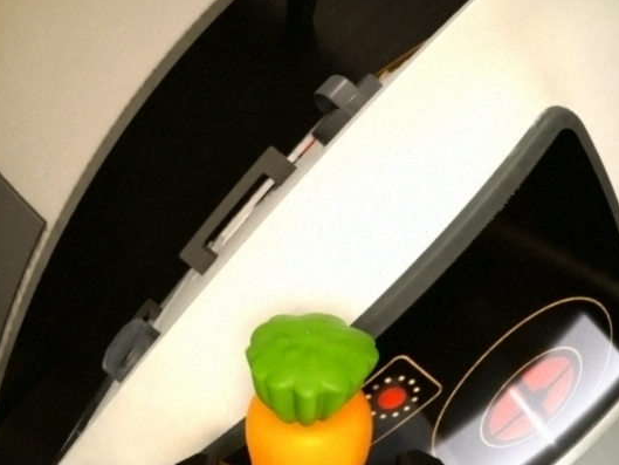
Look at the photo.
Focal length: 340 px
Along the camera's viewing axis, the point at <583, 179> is 0.10 m out.
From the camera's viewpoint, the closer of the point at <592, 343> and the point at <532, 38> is the point at <532, 38>.
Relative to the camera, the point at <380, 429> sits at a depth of 0.12 m.
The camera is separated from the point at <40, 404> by 0.75 m.
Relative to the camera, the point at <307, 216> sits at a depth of 0.09 m.
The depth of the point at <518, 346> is 0.11 m.
